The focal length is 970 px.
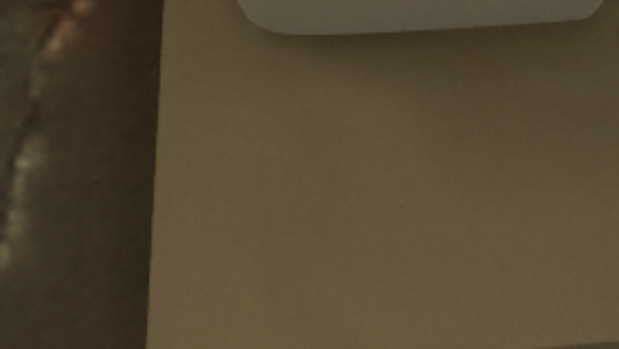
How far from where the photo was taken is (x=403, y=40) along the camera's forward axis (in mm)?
403

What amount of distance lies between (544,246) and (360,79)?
0.331 ft

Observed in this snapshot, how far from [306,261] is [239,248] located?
26 millimetres

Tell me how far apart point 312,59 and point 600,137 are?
122 mm

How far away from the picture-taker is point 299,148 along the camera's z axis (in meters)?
0.390

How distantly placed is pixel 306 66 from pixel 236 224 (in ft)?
0.236

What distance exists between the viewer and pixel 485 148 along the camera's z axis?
1.266 ft

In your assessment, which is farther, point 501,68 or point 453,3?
point 501,68

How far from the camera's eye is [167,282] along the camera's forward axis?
0.377 m

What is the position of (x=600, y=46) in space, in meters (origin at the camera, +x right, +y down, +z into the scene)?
(0.122, -0.054, 0.397)

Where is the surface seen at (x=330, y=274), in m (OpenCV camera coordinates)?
(0.008, 0.038, 0.374)

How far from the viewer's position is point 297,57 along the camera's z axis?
40.3 centimetres

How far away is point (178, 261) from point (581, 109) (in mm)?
172

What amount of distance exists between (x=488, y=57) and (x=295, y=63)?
0.080 meters

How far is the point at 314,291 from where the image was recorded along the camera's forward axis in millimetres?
372

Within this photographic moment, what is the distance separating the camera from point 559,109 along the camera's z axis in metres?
0.389

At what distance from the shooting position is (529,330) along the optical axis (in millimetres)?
362

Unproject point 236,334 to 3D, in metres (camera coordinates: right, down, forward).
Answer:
(-0.027, 0.060, 0.369)

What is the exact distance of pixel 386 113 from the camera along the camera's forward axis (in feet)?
1.289
